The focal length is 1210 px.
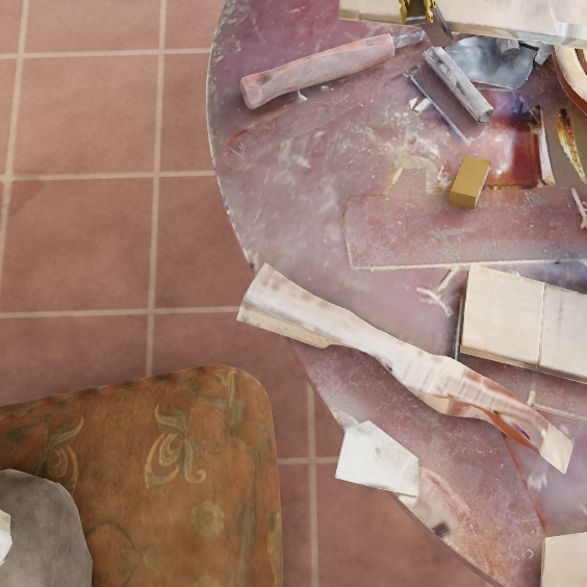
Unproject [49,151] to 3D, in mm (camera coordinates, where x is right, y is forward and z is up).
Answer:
(-473, 2336, 275)

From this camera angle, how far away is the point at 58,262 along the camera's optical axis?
88.02 inches

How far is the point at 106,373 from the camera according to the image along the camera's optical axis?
2.14 metres

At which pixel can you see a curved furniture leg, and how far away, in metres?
(468, 387), 1.236 metres

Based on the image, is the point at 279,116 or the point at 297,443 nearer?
the point at 279,116

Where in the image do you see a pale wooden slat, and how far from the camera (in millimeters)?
(564, 21), 1281 millimeters

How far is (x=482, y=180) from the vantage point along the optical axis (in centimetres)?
134.5

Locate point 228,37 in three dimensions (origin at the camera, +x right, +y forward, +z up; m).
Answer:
(-0.080, 1.473, 0.314)

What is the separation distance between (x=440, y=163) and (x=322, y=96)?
0.17m

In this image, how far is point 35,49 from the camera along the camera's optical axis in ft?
8.00

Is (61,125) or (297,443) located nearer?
(297,443)

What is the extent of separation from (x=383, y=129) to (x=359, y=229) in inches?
5.34

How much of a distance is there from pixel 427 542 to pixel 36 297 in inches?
32.50

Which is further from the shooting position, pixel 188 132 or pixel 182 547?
pixel 188 132

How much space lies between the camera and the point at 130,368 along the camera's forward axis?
2145 mm

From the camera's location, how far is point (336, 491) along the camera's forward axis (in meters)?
2.04

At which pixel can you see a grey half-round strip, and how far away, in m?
(468, 92), 1.400 m

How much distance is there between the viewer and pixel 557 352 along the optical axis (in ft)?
4.16

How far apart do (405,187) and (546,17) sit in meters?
0.25

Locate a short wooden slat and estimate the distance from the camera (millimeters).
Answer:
(581, 354), 1265 millimeters

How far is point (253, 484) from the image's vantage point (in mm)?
1749
